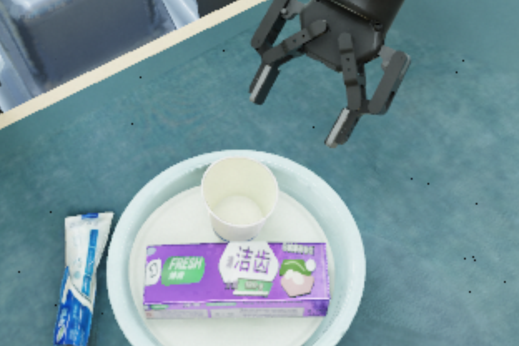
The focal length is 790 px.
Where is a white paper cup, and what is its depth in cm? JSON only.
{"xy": [253, 198], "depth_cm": 82.9}
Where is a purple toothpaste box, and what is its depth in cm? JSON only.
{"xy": [242, 290], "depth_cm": 74.6}
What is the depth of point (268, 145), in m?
0.956
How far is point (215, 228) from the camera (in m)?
0.798
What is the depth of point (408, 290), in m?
0.855
